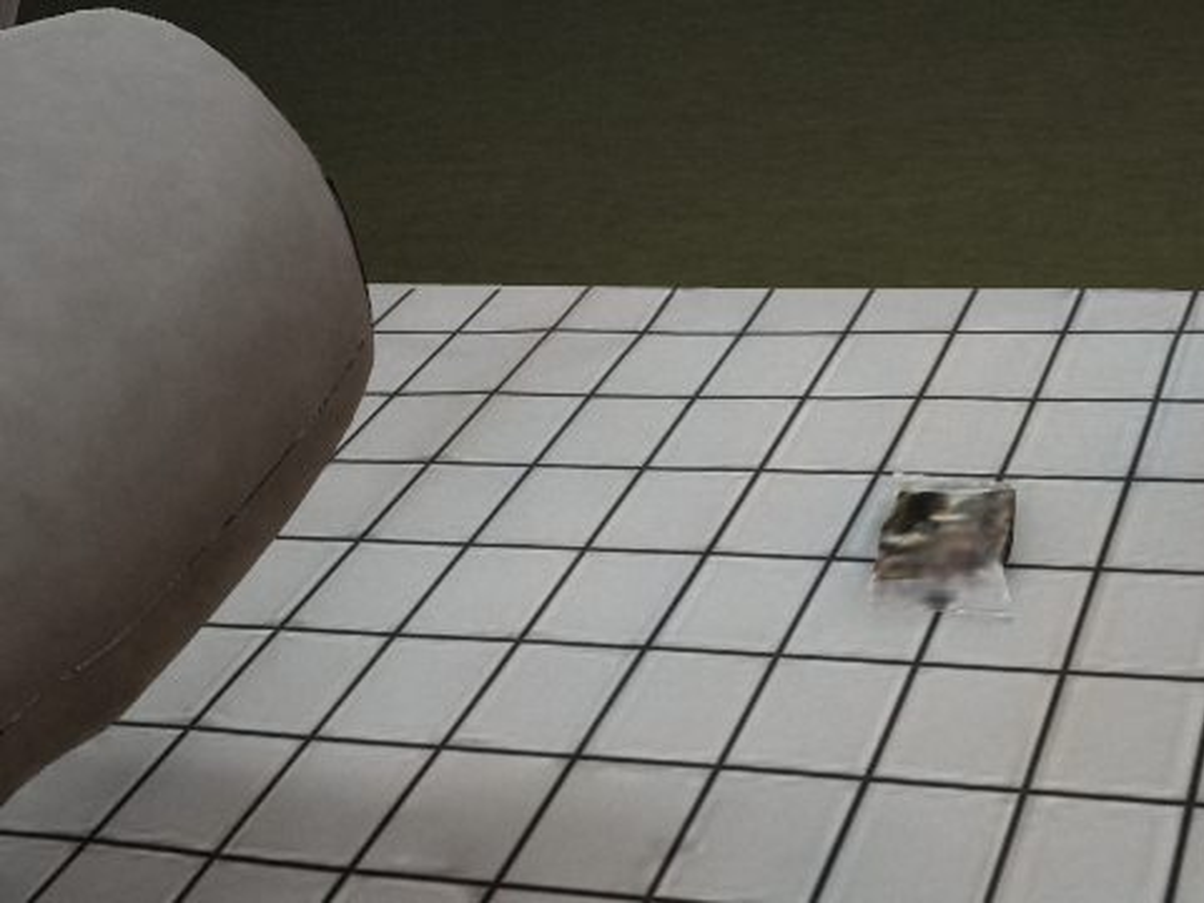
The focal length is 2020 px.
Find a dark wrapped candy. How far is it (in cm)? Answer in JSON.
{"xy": [924, 558], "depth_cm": 54.9}
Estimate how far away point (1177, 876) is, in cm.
43.1
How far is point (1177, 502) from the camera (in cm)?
56.7
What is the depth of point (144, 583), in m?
0.282
